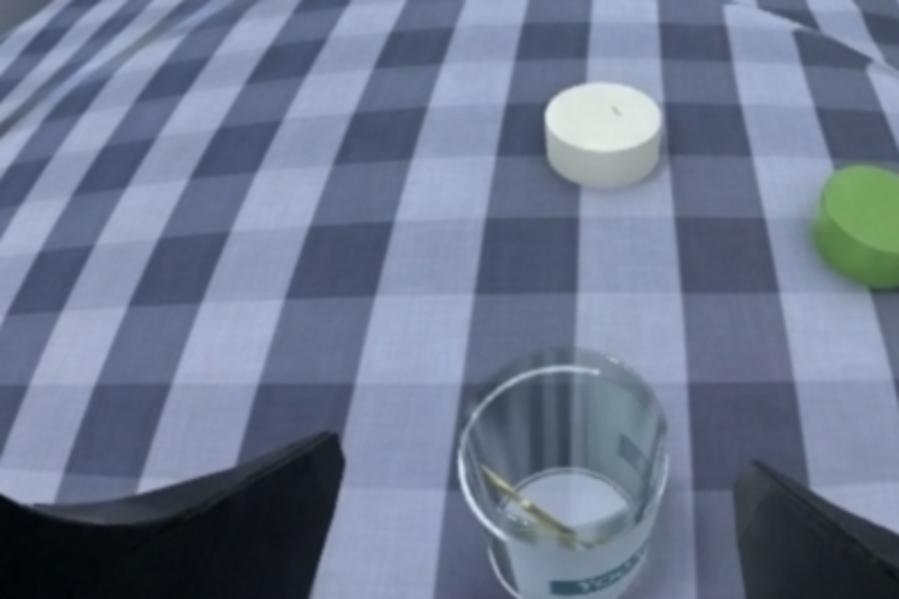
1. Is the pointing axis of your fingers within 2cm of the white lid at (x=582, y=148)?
no
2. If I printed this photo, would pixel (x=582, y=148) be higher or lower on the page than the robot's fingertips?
higher
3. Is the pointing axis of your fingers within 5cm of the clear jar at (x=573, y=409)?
yes
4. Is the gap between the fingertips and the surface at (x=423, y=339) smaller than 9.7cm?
no
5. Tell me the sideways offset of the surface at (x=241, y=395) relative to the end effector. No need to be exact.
left: 11cm
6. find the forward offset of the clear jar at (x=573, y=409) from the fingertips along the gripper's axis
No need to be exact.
3cm
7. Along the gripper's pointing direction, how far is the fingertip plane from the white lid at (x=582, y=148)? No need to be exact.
17cm
